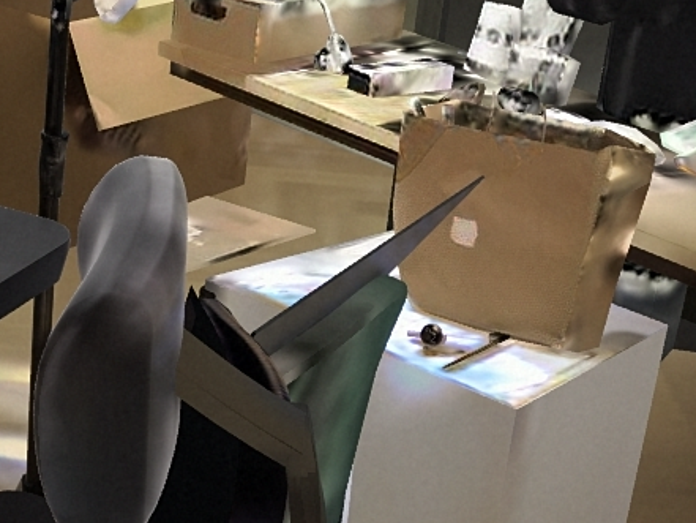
The camera sees the surface at (395,244) at a depth of 1.41 meters.
Of the surface at (136,489) and the surface at (46,174), the one sitting further away is the surface at (46,174).
Weighing the surface at (37,402) against the surface at (51,229) for camera distance, the nearer is the surface at (37,402).
When the surface at (363,274) and the surface at (30,470) are compared by camera distance, the farther is the surface at (30,470).
